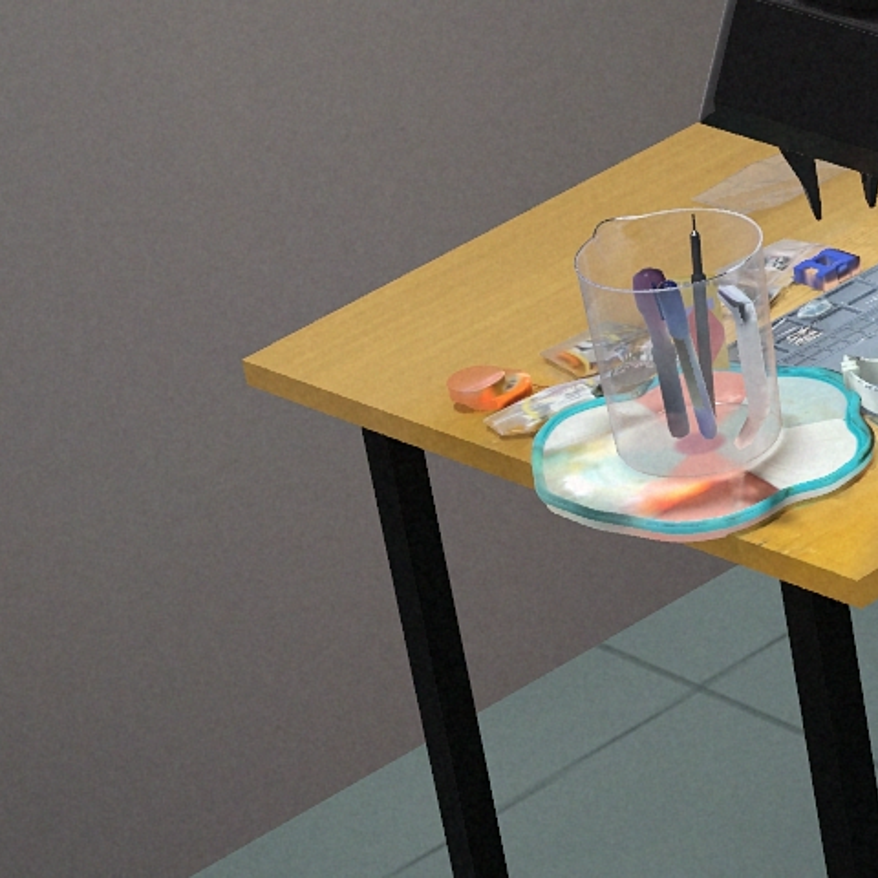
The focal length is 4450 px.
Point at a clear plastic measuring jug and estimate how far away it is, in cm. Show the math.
Location: (714, 335)
Opposite edges: (664, 210), (693, 477)
Span in pixels = sqrt((693 - 664)^2 + (477 - 210)^2) = 269 px
Actual span: about 18.1 cm
Depth = focal length * actual span / span in pixels = 4450 * 18.1 / 269 = 299.4 cm
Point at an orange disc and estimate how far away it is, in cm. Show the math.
Location: (498, 390)
Opposite edges: (448, 387), (531, 387)
Span in pixels = 531 - 448 = 83 px
Actual span: about 5.7 cm
Depth = focal length * actual span / span in pixels = 4450 * 5.7 / 83 = 305.6 cm
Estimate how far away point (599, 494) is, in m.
2.863
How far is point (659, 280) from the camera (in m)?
2.851
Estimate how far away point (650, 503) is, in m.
2.839
